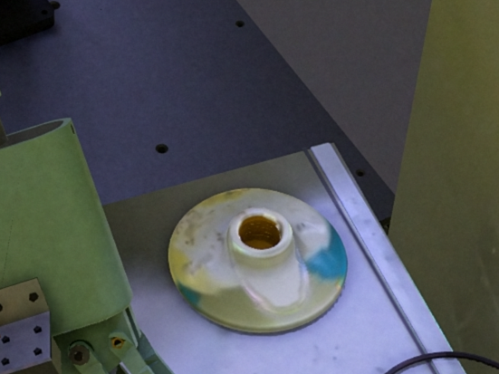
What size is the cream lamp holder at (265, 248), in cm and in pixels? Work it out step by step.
Actual span ≈ 11.5 cm
Edge pixels: (168, 260), (347, 260)
Span in the image = 347 − 168 = 179 px
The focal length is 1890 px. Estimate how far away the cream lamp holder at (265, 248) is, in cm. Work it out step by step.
Depth = focal length × actual span / span in the image = 1890 × 11.5 / 179 = 121.4 cm
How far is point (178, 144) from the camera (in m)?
1.852
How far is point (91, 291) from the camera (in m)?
0.903
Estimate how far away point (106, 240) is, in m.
0.907
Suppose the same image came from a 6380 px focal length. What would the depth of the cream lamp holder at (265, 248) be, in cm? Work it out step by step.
Depth = focal length × actual span / span in the image = 6380 × 11.5 / 179 = 409.9 cm
